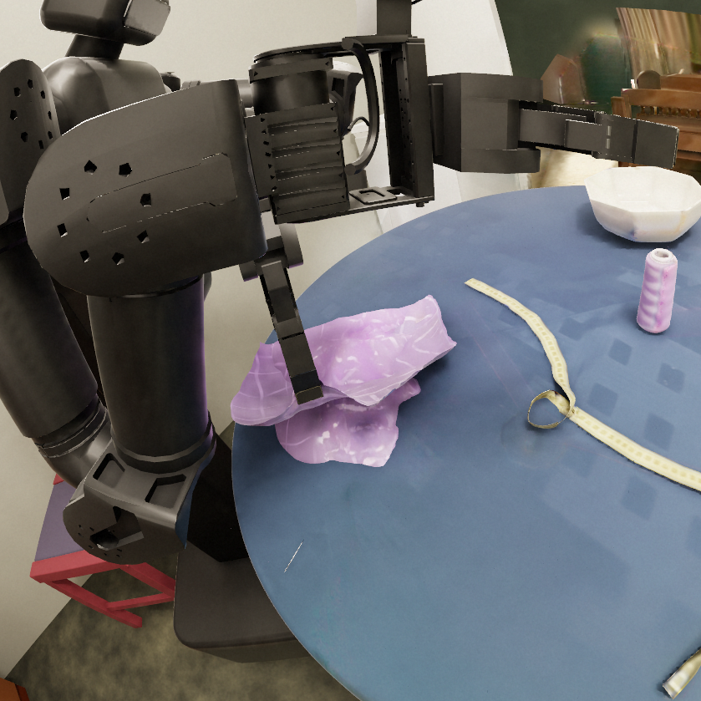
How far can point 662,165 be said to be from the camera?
0.159 meters

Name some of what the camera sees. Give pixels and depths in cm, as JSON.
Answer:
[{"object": "purple fabric", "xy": [349, 413], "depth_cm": 47.7}, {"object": "white octagonal bowl", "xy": [617, 195], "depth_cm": 64.2}, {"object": "lilac thread spool", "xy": [660, 281], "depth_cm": 36.4}]

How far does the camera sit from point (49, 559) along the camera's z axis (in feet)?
2.656

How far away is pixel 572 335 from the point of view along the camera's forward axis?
46.4 centimetres

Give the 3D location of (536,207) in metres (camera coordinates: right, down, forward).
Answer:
(0.388, -0.300, 0.751)

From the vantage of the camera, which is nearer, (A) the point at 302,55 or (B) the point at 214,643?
(A) the point at 302,55

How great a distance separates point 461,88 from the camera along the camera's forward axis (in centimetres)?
16.7

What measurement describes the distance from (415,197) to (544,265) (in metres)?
0.467

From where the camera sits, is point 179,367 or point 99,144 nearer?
point 99,144

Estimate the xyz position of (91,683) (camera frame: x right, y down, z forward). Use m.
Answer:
(-0.952, 1.188, 0.893)

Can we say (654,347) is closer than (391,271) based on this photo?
Yes

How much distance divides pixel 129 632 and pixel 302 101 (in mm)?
1617

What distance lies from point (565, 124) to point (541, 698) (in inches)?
15.13

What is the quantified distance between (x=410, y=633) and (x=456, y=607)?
0.045m

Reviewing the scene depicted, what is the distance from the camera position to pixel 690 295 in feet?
1.405

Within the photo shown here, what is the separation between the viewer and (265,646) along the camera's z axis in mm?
704

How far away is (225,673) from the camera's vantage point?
88.9 centimetres

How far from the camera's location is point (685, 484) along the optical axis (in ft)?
0.882
